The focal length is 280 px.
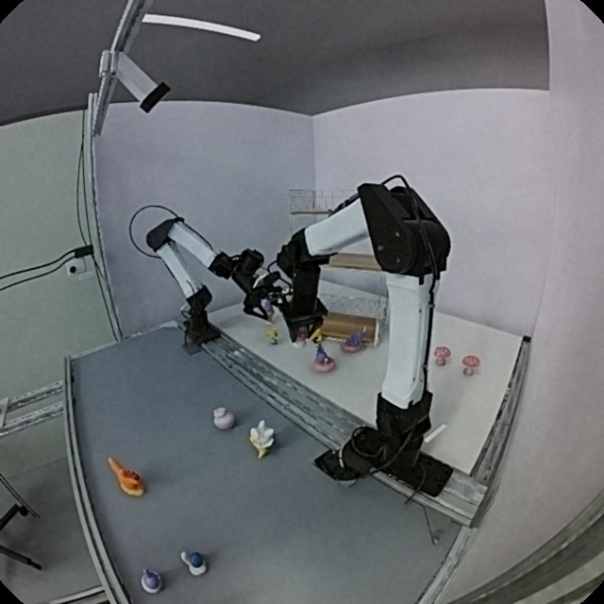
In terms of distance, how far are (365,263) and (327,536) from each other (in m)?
0.725

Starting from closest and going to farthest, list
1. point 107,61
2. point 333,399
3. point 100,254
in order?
point 107,61
point 333,399
point 100,254

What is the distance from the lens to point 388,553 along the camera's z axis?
0.948 feet

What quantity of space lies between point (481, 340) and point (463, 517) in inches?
27.36

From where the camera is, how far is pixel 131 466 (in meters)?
0.436

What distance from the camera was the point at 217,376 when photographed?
29.75 inches

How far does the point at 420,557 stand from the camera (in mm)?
271

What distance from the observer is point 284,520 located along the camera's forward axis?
0.361 meters

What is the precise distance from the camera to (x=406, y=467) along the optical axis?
0.406 m

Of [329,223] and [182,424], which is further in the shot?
[182,424]

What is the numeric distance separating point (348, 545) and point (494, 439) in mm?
403

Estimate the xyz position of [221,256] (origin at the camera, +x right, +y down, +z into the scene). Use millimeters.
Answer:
(-265, -150, 895)

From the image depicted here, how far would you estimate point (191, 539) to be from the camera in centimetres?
31.3

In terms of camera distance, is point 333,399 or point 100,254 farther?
point 100,254

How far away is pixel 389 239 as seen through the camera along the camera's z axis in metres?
0.321

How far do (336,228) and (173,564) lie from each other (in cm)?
59.7

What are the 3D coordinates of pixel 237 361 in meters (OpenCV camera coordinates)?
(-0.188, 0.174, 0.798)
